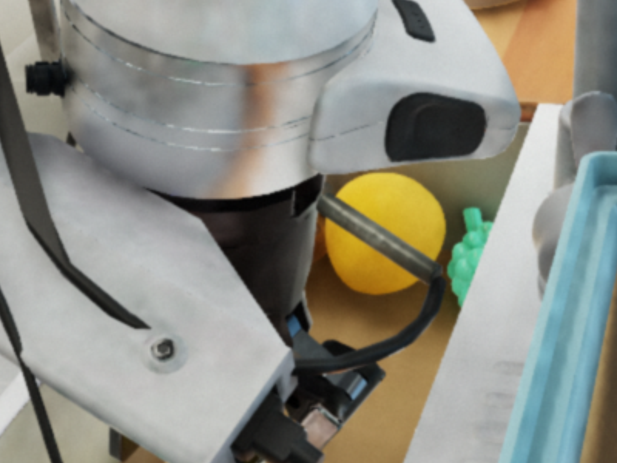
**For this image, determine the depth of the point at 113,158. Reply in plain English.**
Approximately 0.343 m.

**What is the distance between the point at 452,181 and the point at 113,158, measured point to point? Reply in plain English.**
It comes to 0.346 m.

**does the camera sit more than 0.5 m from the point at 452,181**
Yes

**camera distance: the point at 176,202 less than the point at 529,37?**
Yes

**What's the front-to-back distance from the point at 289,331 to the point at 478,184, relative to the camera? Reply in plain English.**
0.255 m more distance.

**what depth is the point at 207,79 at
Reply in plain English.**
Roughly 0.316 m from the viewpoint.

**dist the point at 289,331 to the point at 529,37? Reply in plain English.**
roughly 0.351 m

